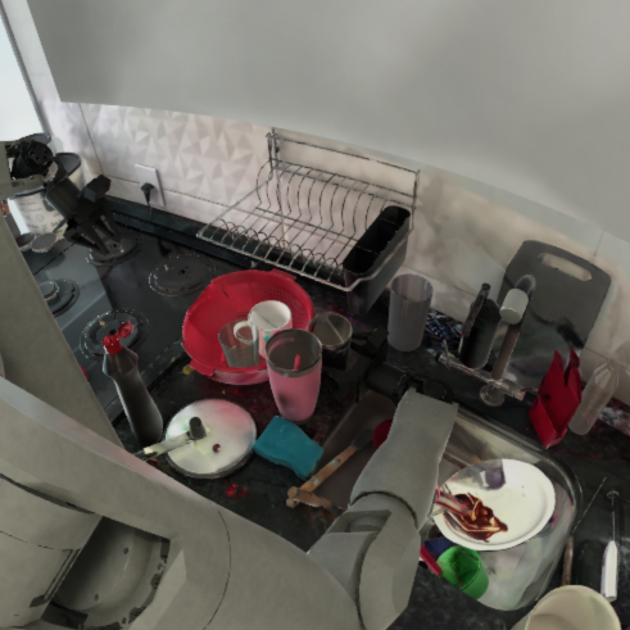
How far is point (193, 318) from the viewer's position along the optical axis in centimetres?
102.7

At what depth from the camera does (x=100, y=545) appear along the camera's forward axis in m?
0.247

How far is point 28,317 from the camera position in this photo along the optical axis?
1.129 feet

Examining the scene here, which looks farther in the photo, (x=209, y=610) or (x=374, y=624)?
(x=374, y=624)

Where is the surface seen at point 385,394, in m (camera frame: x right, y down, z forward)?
(0.125, 0.136, 0.902)

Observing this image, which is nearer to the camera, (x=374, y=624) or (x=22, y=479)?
(x=22, y=479)

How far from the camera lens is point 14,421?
17.7cm

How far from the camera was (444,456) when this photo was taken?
1.019 metres

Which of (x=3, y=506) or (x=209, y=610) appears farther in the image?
(x=209, y=610)

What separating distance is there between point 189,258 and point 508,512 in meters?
0.904

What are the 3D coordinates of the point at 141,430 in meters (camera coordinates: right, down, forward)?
(-0.298, 0.198, 0.846)

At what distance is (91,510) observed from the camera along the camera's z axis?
196 millimetres

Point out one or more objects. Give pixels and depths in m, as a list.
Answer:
- pink tumbler (281, 359): 0.887 m
- white plate (467, 515): 0.885 m
- silver pressure cooker lid (177, 444): 0.851 m
- black bottle (136, 406): 0.813 m
- translucent cylindrical container (406, 336): 1.015 m

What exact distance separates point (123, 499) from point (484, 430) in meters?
0.856

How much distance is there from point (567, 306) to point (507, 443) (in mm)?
279

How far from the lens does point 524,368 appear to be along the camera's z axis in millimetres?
955

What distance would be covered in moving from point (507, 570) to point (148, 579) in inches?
32.39

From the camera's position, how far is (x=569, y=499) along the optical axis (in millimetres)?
843
